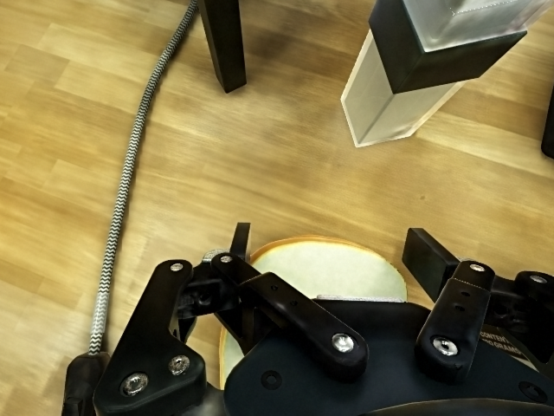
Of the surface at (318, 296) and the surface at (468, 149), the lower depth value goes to the surface at (318, 296).
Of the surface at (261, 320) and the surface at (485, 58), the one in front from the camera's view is the surface at (261, 320).
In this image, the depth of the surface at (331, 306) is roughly 0.09 m.
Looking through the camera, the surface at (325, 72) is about 0.23 m away.
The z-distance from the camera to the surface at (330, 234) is 0.20 m.
